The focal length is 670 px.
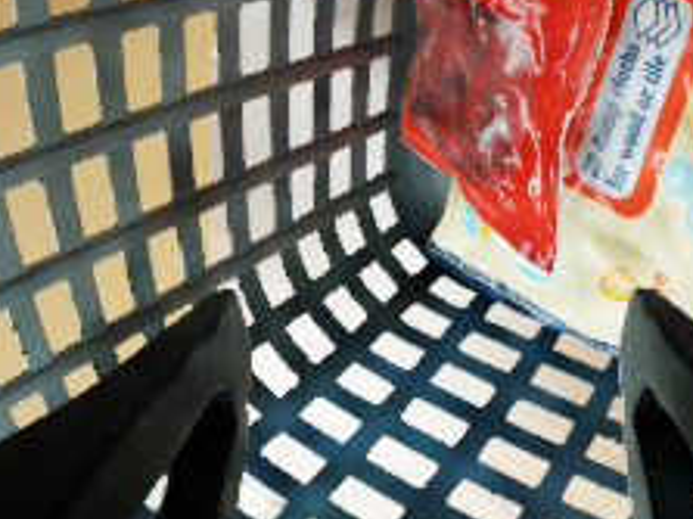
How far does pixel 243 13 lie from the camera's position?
1.287ft

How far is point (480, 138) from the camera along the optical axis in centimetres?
22.8

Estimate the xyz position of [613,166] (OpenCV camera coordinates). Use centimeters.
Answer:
(9.2, -3.1, 21.6)

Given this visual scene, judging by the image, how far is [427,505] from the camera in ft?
0.750

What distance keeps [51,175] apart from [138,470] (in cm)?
14.5

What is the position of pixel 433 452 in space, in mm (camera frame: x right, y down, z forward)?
(31, 73, 246)

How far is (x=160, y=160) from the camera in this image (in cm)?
44.1

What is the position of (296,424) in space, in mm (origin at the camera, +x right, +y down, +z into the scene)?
(-20, 64, 258)

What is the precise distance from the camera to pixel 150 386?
72 millimetres

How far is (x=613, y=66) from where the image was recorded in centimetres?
20.5

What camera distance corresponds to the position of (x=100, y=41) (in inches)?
7.08

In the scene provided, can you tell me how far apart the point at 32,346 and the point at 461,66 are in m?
0.177

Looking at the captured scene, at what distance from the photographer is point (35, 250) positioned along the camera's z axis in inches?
15.37

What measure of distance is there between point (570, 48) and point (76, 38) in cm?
14.6

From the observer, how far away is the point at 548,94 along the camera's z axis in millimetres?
199

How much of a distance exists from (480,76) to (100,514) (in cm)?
19.5
